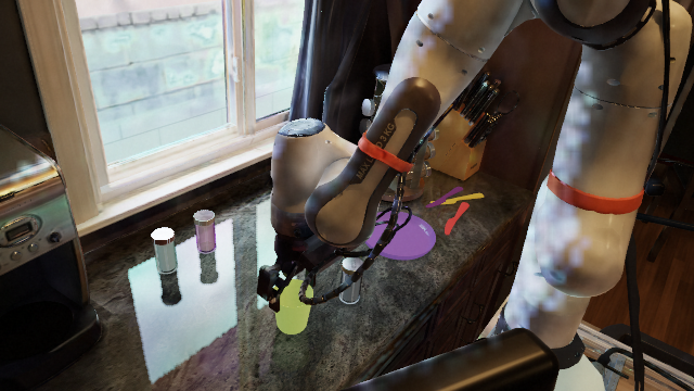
<question>How far away from the viewer does the surface at (414, 80) sit? Report lengths in inches.</question>
<answer>22.9</answer>
<question>Tell me the distance from the viewpoint to the surface at (616, 68). Report lengths in inches.</question>
<answer>21.6</answer>
<question>As seen in the photo, which lies farther from the camera: the surface at (375, 26) or the spice jar at (166, 264)?</question>
<answer>surface at (375, 26)</answer>
